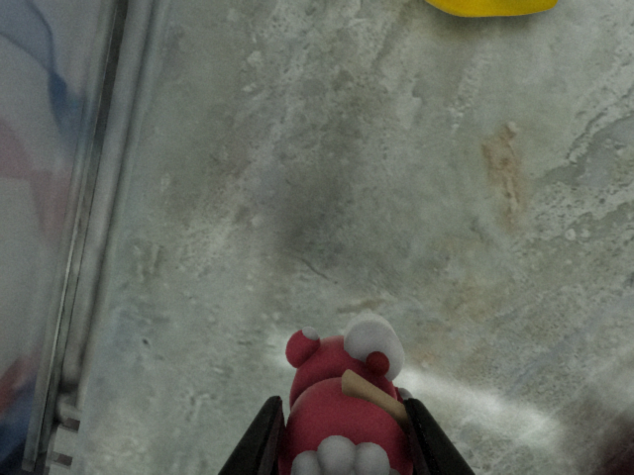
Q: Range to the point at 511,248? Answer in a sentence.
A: Seen from the camera, the point at 511,248 lies at a depth of 174 mm.
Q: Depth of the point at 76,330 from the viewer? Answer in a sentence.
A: The point at 76,330 has a depth from the camera of 238 mm.
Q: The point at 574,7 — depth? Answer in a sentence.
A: The point at 574,7 sits 158 mm from the camera.
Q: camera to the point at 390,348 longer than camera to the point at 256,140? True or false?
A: false
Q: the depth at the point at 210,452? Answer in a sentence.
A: Looking through the camera, the point at 210,452 is about 200 mm away.
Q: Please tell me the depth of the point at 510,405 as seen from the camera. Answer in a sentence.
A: The point at 510,405 sits 183 mm from the camera.
